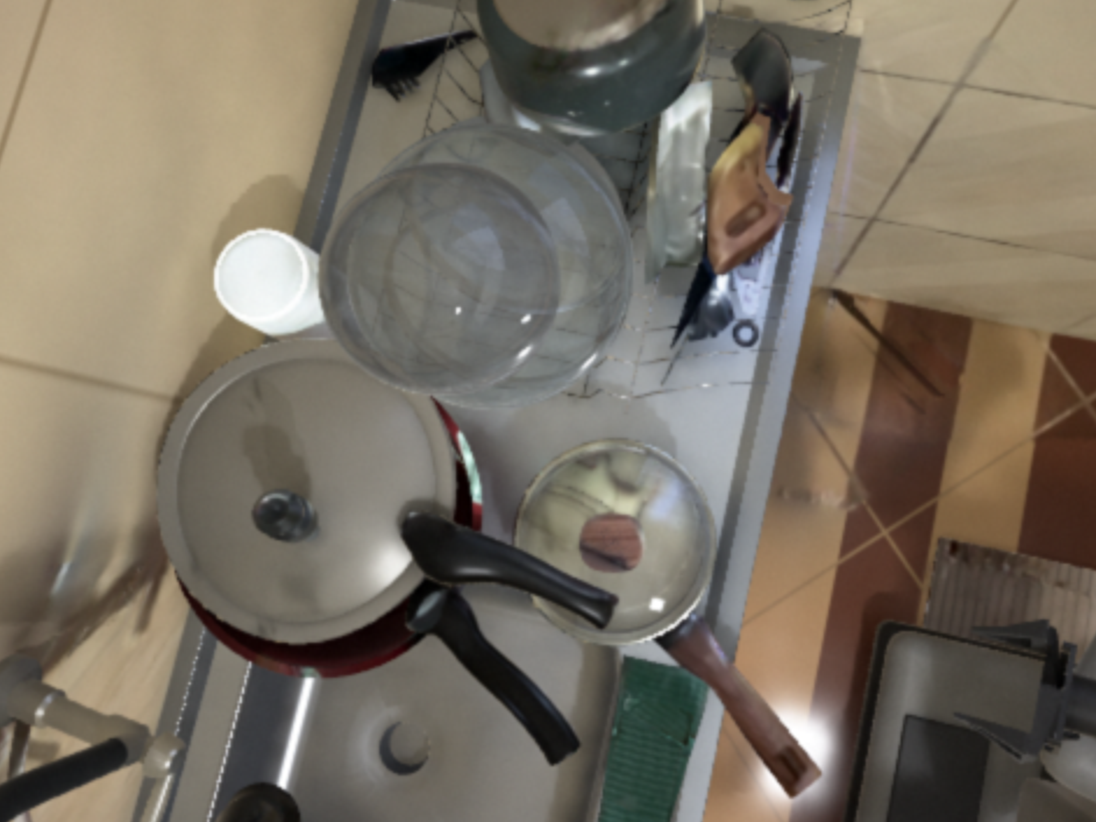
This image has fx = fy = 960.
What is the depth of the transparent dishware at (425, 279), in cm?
73.0
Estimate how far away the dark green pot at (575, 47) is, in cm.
84.6
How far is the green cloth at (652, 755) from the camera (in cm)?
92.4
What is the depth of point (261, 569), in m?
0.787
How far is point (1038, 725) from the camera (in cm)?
93.3
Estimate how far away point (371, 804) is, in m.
1.033
